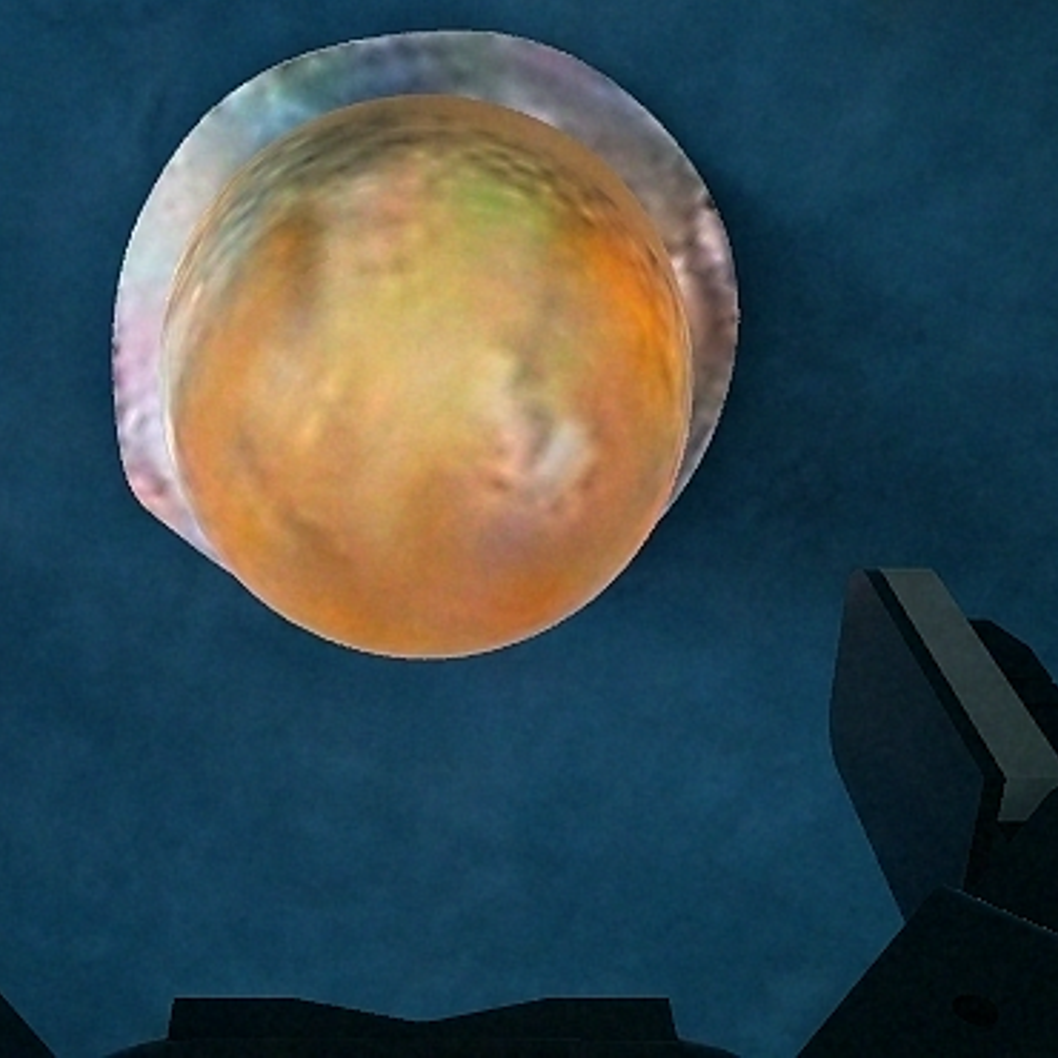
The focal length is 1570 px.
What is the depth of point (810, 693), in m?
0.26
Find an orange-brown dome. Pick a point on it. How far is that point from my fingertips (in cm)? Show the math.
Where the fingertips would meet: pixel (408, 620), depth ≈ 16.1 cm
Orange-brown dome: pixel (444, 418), depth ≈ 18.5 cm
Ahead = object depth - fingertip depth = 18.5 - 16.1 = 2.4 cm
Right of the fingertips ≈ 0.5 cm
Down from the fingertips ≈ -2.2 cm
Total distance = sqrt(ahead^2 + right^2 + down^2) = sqrt(2.4^2 + 0.5^2 + (-2.2)^2) = 3.3 cm
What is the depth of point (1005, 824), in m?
0.12
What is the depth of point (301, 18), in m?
0.21
